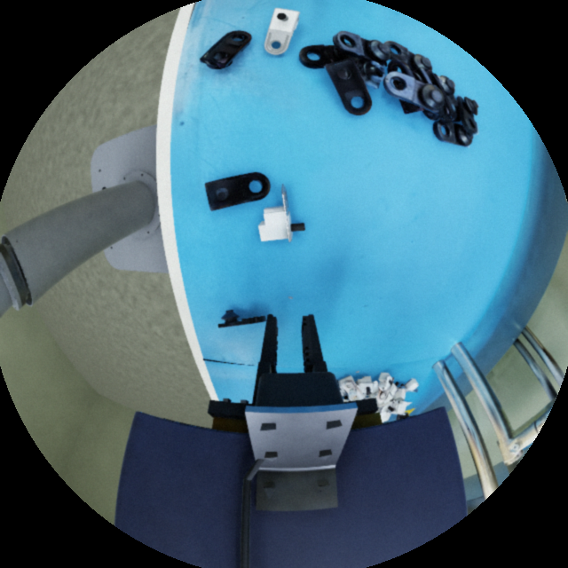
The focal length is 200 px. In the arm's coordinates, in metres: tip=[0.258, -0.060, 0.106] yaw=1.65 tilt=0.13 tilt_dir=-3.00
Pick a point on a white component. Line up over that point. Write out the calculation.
White component: at (271, 231)
Where the gripper would land: (289, 284)
Offset right in the image ~ -0.013 m
Offset up in the image ~ 0.053 m
Image right, in the arm's axes = (cos(yaw), sin(yaw)) = (cos(1.65), sin(1.65)) = (-0.079, 0.997)
Image up, in the arm's axes = (-sin(yaw), cos(yaw)) = (-0.997, -0.079)
Move = offset right * image right + offset up * image up = -0.013 * (-0.079, 0.997) + 0.053 * (-0.997, -0.079) = (-0.052, -0.017) m
New position = tip + move = (0.258, -0.060) + (-0.052, -0.017) = (0.206, -0.077) m
Length of the move = sqrt((-0.052)**2 + (-0.017)**2) = 0.055 m
Already lined up (within 0.02 m)? 0.055 >= 0.02, so no
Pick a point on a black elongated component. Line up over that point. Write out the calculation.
Black elongated component: at (228, 315)
Where the gripper would land: (289, 284)
Offset right in the image ~ -0.055 m
Offset up in the image ~ -0.026 m
Image right, in the arm's axes = (cos(yaw), sin(yaw)) = (cos(1.65), sin(1.65)) = (-0.079, 0.997)
Image up, in the arm's axes = (-sin(yaw), cos(yaw)) = (-0.997, -0.079)
Move = offset right * image right + offset up * image up = -0.055 * (-0.079, 0.997) + (-0.026) * (-0.997, -0.079) = (0.030, -0.053) m
New position = tip + move = (0.258, -0.060) + (0.030, -0.053) = (0.288, -0.113) m
Length of the move = sqrt(0.030**2 + (-0.053)**2) = 0.061 m
Already lined up (within 0.02 m)? 0.061 >= 0.02, so no
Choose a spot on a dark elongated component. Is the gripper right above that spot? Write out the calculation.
Dark elongated component: at (422, 100)
Where the gripper would land: (289, 284)
Offset right in the image ~ 0.088 m
Offset up in the image ~ 0.161 m
Image right, in the arm's axes = (cos(yaw), sin(yaw)) = (cos(1.65), sin(1.65)) = (-0.079, 0.997)
Image up, in the arm's axes = (-sin(yaw), cos(yaw)) = (-0.997, -0.079)
Move = offset right * image right + offset up * image up = 0.088 * (-0.079, 0.997) + 0.161 * (-0.997, -0.079) = (-0.167, 0.075) m
New position = tip + move = (0.258, -0.060) + (-0.167, 0.075) = (0.091, 0.015) m
Length of the move = sqrt((-0.167)**2 + 0.075**2) = 0.183 m
Lined up (within 0.02 m)? 0.183 >= 0.02, so no
